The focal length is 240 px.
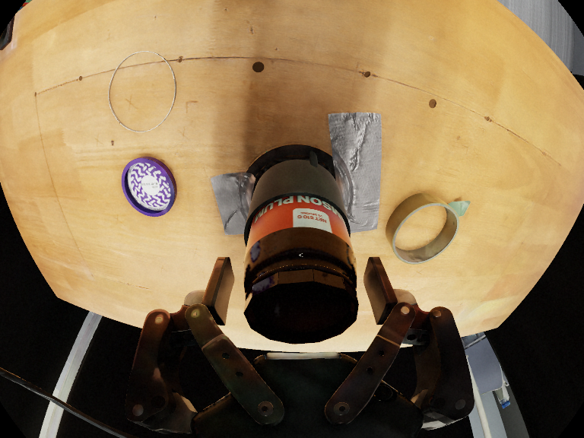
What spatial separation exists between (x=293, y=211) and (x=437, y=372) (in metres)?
0.113

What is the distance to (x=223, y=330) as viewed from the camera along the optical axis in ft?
1.198

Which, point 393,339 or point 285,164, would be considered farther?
point 285,164

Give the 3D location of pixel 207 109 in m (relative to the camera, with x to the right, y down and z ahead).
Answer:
(-0.073, -0.094, 0.182)

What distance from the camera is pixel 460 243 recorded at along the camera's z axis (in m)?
0.267

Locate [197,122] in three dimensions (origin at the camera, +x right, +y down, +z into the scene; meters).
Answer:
(-0.084, -0.085, 0.187)

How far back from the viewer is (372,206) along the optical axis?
0.235 metres

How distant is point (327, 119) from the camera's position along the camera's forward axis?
0.189 meters

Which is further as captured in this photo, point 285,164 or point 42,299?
point 42,299

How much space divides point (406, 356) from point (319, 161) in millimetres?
757

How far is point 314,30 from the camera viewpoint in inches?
5.76

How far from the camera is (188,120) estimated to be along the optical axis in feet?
0.609

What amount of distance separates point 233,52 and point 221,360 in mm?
206

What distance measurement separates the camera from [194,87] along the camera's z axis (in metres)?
0.170

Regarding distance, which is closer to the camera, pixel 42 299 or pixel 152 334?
pixel 152 334

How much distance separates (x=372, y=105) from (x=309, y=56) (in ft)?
0.221

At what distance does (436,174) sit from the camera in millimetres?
214
